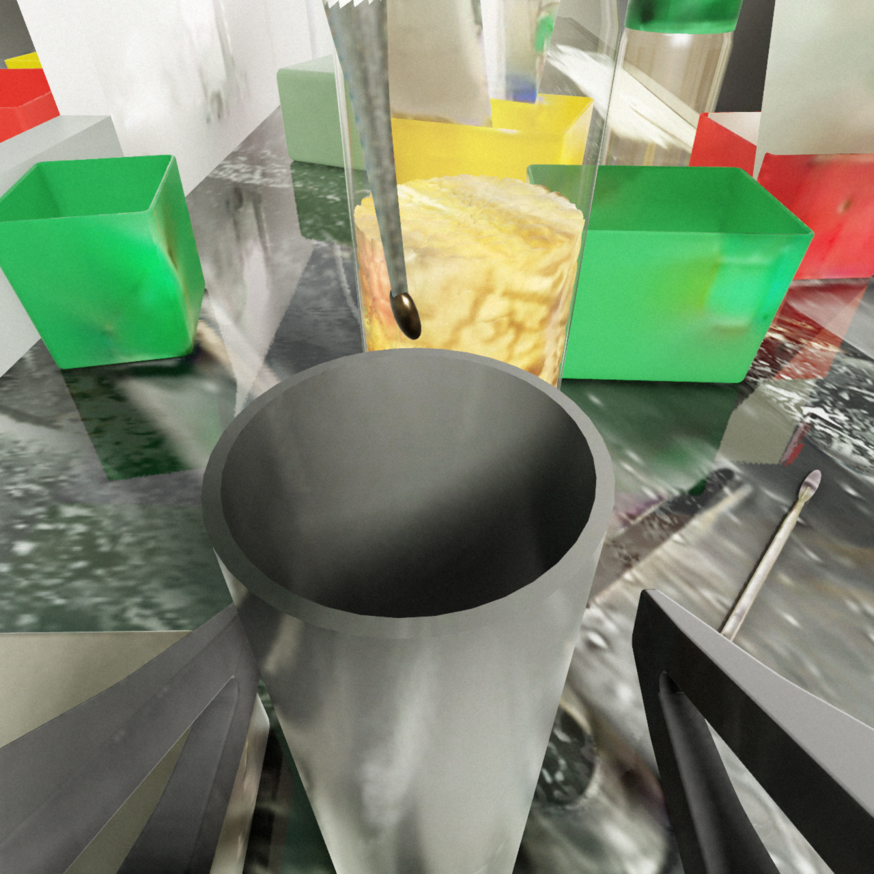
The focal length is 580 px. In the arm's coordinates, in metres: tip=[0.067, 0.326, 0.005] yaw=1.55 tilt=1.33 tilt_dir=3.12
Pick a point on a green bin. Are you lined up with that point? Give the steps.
Green bin: pixel (78, 258)
Where the gripper would land if it went straight down: (443, 785)
Gap right in the picture ≈ -0.195 m
Gap up in the picture ≈ 0.221 m
Picture right, in the arm's axes = (cos(yaw), sin(yaw)) = (cos(1.55), sin(1.55)) = (0.021, 1.000)
Picture up, in the arm's axes = (-sin(yaw), cos(yaw)) = (-1.000, 0.021)
Move = gap right * picture right + gap up * picture up = -0.195 * (0.021, 1.000) + 0.221 * (-1.000, 0.021) = (-0.225, -0.190) m
Target = tip + move = (0.067, 0.326) + (-0.225, -0.190) = (-0.158, 0.136) m
Distance to move = sqrt((-0.225)^2 + (-0.190)^2) = 0.294 m
Lined up (within 0.02 m)? 0.294 >= 0.02, so no
